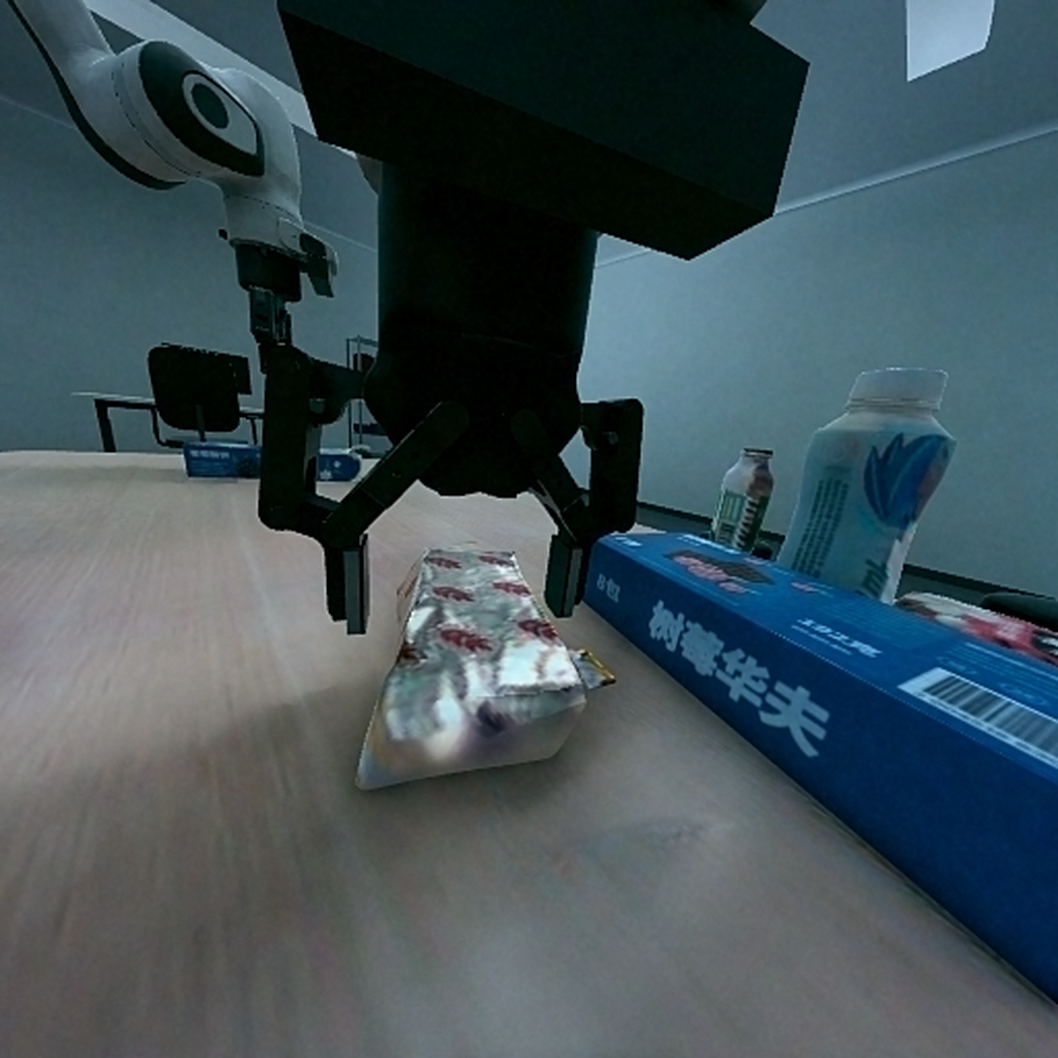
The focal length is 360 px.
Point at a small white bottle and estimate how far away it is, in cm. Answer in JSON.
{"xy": [734, 509], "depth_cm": 32.9}
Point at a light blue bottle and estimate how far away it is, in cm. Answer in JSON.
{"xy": [895, 453], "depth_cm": 20.2}
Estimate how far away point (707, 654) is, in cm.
16.5
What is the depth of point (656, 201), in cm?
7.6
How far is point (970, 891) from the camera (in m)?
0.095
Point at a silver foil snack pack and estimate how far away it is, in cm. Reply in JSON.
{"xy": [492, 691], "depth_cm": 12.3}
